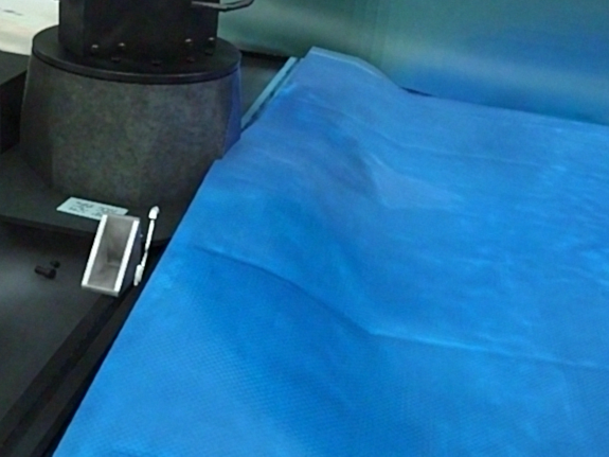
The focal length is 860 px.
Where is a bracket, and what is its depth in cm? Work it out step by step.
Location: (118, 263)
Endpoints: (108, 294), (126, 215)
Size in pixels = √((126 - 108)² + (294 - 215)²) = 81 px
Physical size ≈ 3.9 cm
Distance from the camera = focal length · physical size / size in pixels = 860 · 3.9 / 81 = 41.4 cm
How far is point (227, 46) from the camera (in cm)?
53.5
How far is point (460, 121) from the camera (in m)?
0.785
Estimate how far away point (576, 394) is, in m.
0.405
